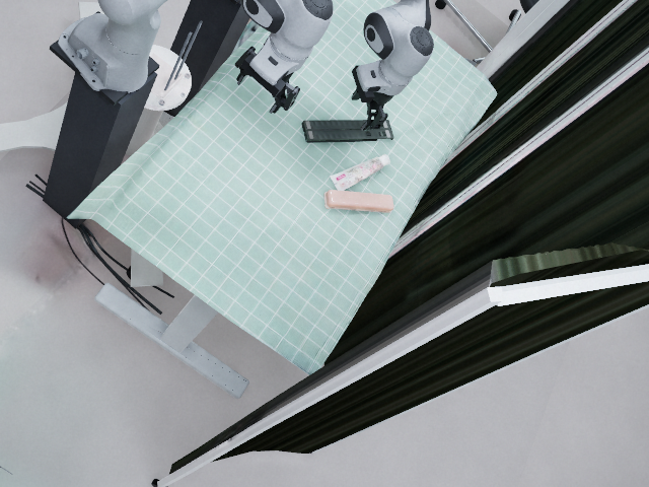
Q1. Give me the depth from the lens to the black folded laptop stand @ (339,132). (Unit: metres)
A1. Approximately 2.17 m.

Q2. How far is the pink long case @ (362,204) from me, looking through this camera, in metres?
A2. Approximately 2.10 m.

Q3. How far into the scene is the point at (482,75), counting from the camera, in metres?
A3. Approximately 2.51 m.

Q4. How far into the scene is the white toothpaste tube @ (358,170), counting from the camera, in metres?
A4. Approximately 2.14 m.

